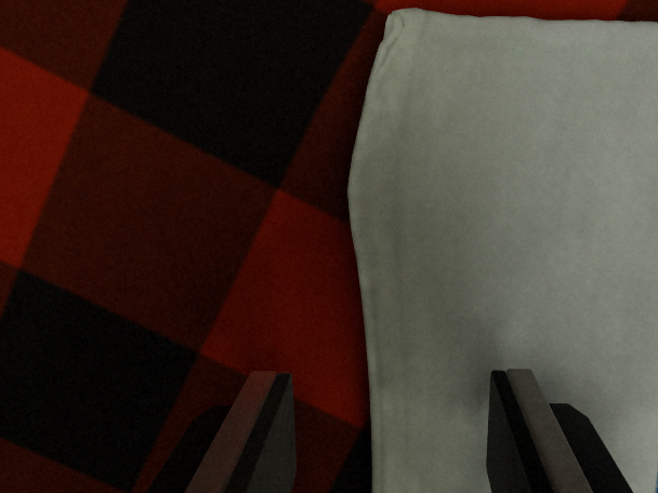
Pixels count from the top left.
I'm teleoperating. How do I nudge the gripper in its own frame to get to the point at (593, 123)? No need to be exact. right: 4cm, up: 5cm, forward: 1cm
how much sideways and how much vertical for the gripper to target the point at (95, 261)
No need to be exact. left: 6cm, up: 3cm
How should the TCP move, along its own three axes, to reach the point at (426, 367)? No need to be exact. right: 1cm, up: 1cm, forward: 1cm
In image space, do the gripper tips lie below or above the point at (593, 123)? below
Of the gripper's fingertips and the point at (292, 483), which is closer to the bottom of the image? the point at (292, 483)
